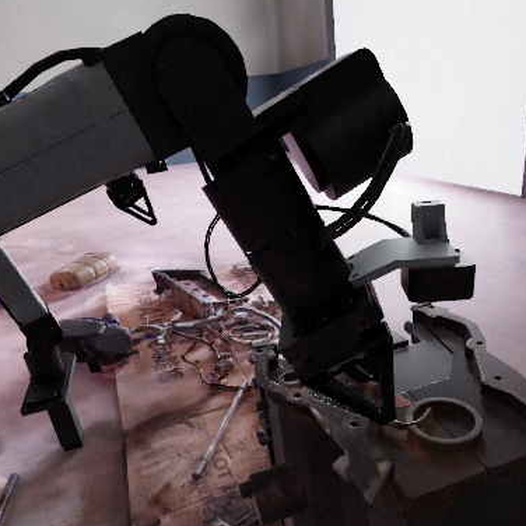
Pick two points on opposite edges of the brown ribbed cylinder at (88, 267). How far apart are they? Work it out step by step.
Real size ~ 32.1 cm
Edges: (53, 288), (113, 254)
Apparent size = sqrt((113 - 53)**2 + (288 - 254)**2) = 69 px
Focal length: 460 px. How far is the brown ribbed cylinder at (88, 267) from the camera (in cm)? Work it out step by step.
Depth = focal length * real size / apparent size = 460 * 32.1 / 69 = 214.0 cm
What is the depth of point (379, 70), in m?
0.27
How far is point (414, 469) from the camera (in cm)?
33.2
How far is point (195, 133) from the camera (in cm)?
23.8
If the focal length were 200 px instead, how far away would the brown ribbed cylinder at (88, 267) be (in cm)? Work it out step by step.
Depth = focal length * real size / apparent size = 200 * 32.1 / 69 = 93.0 cm
